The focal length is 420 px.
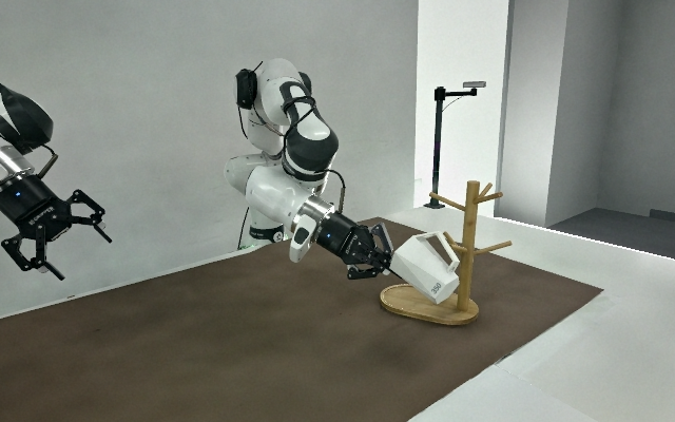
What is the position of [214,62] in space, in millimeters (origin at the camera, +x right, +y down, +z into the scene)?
(-499, -602, 1723)

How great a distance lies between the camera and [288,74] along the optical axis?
1.008 m

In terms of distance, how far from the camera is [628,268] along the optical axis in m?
1.145

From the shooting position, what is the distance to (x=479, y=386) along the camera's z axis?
69.7 centimetres

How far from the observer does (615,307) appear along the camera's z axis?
0.946 metres

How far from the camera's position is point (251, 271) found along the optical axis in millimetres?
1179

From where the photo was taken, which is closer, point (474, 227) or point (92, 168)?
point (474, 227)

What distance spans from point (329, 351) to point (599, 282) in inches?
28.68

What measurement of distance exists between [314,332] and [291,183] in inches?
12.28

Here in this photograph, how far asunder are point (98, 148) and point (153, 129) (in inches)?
8.04

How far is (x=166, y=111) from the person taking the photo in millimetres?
1649

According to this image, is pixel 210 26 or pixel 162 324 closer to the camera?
pixel 162 324

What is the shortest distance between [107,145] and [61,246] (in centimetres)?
39.9

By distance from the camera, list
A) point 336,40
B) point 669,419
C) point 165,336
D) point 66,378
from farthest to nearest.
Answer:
1. point 336,40
2. point 165,336
3. point 66,378
4. point 669,419

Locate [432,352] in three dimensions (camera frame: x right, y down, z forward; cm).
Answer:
(17.8, 26.5, 79.1)

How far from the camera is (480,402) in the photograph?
0.662 m

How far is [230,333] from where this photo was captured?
878 millimetres
